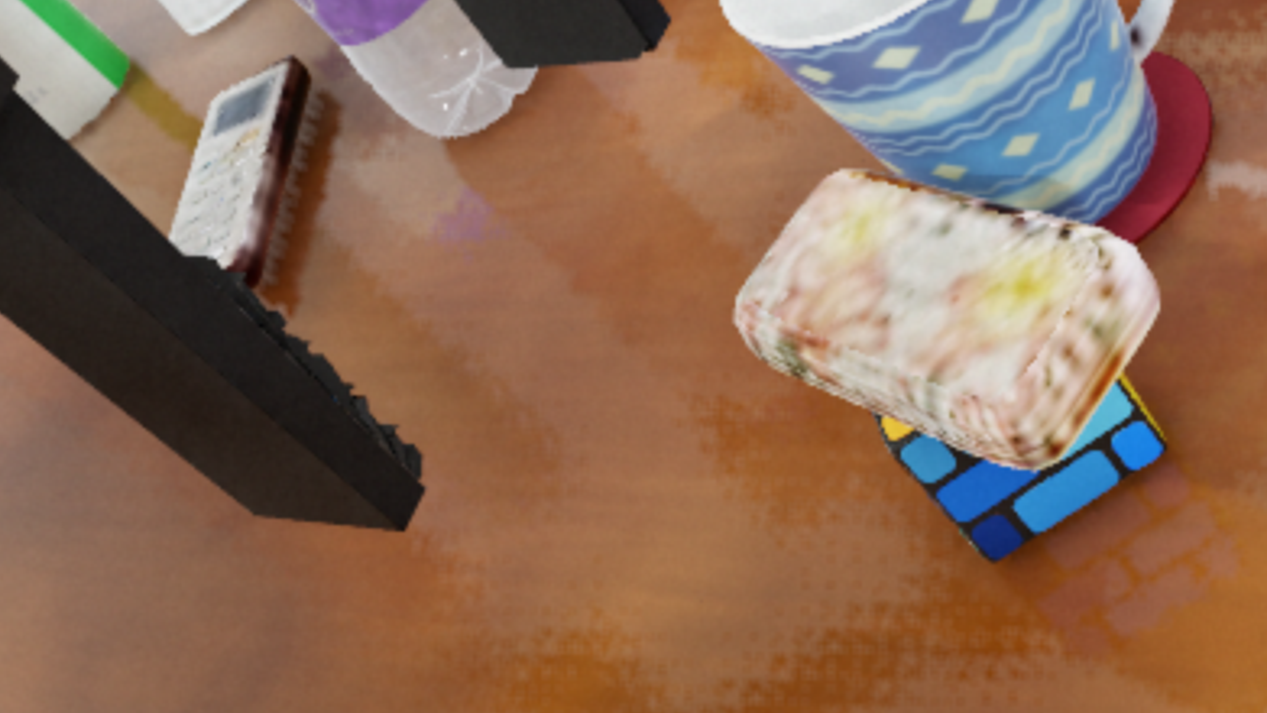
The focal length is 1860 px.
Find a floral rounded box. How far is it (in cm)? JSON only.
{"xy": [837, 283], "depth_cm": 44.2}
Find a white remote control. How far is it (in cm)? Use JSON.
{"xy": [234, 225], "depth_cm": 75.3}
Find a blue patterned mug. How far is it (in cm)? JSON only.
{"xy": [951, 50], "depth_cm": 45.0}
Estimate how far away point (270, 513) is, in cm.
25.0
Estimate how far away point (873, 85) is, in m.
0.460
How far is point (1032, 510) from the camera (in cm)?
44.9
